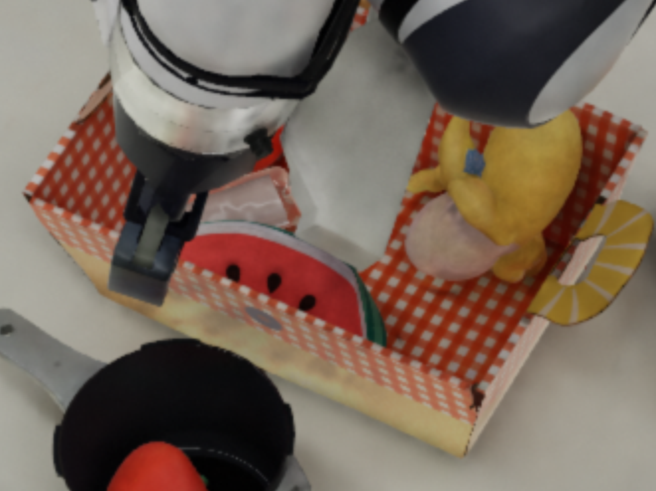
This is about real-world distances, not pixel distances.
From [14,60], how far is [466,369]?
1.064 feet

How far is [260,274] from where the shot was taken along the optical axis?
2.059 meters

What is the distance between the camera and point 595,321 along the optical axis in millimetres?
2098

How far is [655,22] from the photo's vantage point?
220.3 cm

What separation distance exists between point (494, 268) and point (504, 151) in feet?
0.223

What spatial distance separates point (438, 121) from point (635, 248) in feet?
0.550

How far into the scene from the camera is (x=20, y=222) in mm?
2157

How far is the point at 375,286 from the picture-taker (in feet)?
6.912

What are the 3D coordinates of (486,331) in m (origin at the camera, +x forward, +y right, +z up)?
(2.086, 0.081, -0.044)

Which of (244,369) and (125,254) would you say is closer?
(125,254)

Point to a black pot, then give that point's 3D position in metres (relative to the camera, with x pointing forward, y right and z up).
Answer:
(244,482), at (2.056, -0.042, -0.119)

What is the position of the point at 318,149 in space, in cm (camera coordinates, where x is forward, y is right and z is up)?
(179.0, -0.4, 4.2)

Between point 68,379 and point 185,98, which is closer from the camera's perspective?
point 185,98

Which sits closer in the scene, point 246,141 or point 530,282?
point 246,141

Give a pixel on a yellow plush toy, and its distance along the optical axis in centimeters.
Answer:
(458, 228), 204.4 centimeters

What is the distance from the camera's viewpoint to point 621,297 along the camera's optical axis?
2.105m

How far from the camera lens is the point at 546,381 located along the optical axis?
2.080 meters

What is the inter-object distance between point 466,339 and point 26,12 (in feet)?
1.085

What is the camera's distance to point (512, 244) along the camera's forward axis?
2.046 meters
